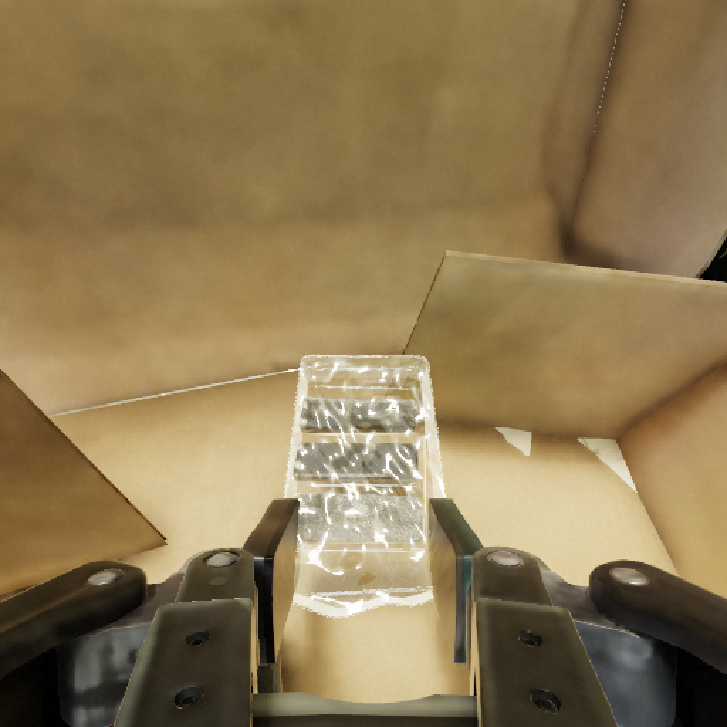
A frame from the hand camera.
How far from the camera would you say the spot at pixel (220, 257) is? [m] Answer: I'd say 0.167 m.
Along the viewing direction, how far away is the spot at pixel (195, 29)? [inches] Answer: Its depth is about 5.2 in.
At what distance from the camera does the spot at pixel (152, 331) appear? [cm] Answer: It's 17.4 cm away.
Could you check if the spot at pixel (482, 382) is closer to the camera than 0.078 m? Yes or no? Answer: no
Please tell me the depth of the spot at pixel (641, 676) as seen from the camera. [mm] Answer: Looks like 67 mm.
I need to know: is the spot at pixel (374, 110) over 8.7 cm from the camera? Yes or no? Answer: yes
